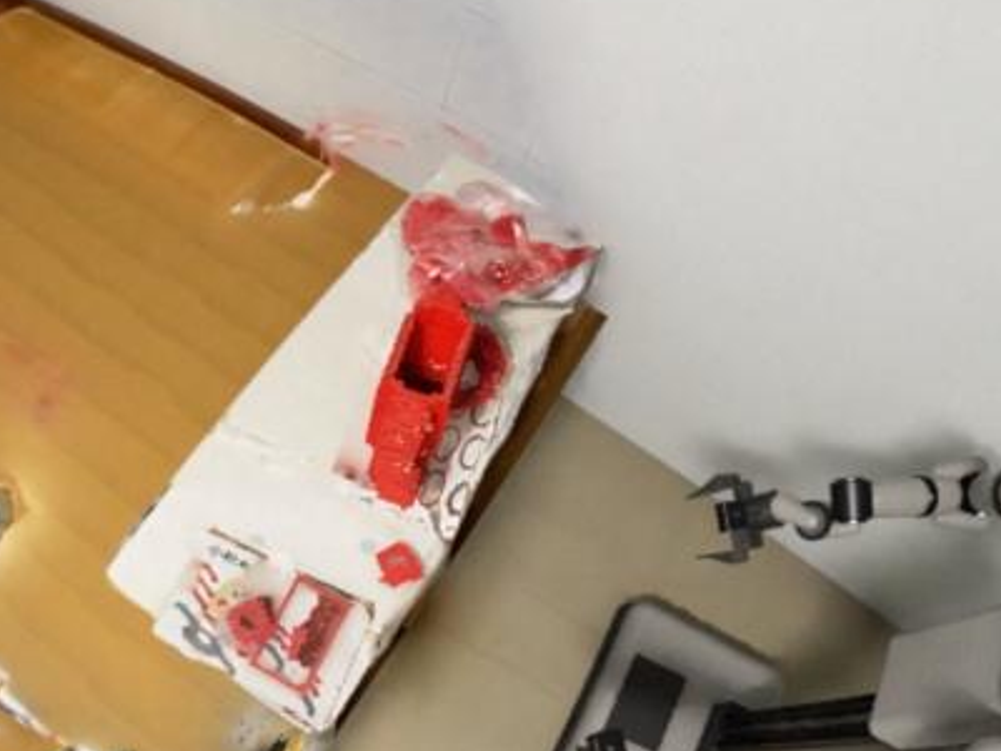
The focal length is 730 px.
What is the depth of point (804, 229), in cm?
119.8
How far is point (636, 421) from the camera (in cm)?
197.6
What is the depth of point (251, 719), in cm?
120.1
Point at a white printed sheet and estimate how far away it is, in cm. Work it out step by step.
Pixel: (233, 564)
Edge pixels: (183, 570), (360, 676)
Span in the image = √((360 - 183)² + (676 - 570)²) = 206 px
Actual span ≈ 29.2 cm
Distance = focal length × actual span / span in the image = 730 × 29.2 / 206 = 103.5 cm
